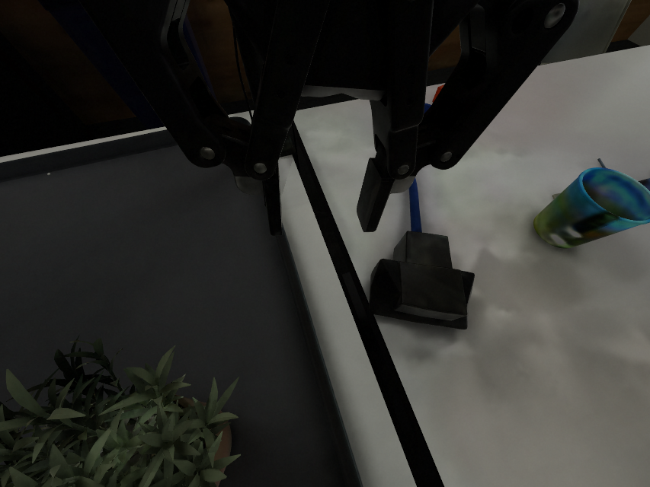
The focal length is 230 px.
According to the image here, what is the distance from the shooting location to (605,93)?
46.0cm

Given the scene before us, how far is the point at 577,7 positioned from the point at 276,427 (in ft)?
0.943

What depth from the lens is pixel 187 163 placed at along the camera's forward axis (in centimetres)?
34.5

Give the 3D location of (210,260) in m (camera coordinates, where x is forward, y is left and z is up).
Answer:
(0.271, 0.134, -0.021)

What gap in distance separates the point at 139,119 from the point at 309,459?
1.798 metres

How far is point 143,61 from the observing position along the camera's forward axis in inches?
2.54

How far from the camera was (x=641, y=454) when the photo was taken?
200 millimetres

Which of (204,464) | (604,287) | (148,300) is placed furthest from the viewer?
(604,287)

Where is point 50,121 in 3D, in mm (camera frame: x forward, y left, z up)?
(1223, 1448, 642)

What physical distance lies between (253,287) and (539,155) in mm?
482

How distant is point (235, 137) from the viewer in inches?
3.53

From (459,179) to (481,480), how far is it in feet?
1.116

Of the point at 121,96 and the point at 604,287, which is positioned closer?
the point at 604,287

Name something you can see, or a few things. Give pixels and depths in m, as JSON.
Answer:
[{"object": "potted plant", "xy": [188, 437], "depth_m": 0.106}, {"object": "cup", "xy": [605, 189], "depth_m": 0.269}]

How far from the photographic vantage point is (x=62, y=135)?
4.233 feet

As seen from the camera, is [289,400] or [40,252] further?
[40,252]

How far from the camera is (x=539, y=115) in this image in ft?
1.397

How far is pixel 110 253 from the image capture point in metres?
0.274
